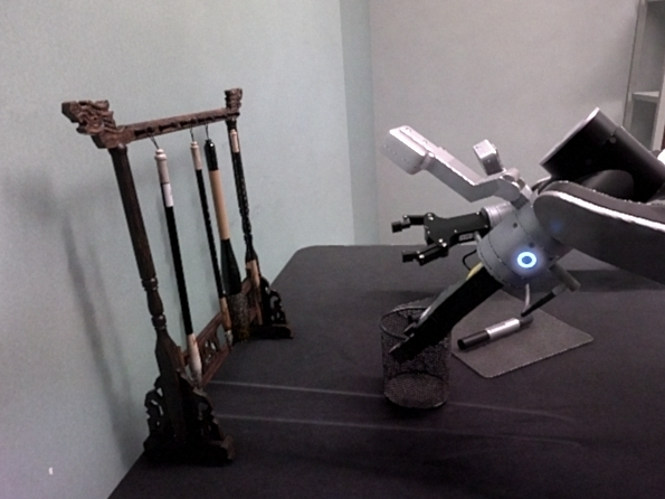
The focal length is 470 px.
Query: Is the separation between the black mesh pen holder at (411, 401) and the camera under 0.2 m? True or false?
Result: false
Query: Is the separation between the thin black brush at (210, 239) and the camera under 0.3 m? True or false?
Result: false
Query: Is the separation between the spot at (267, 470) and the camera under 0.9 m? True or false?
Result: true
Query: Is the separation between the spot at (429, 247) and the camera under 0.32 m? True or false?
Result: false
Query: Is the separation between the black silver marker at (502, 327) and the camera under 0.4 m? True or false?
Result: false
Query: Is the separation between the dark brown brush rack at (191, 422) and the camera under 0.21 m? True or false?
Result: false
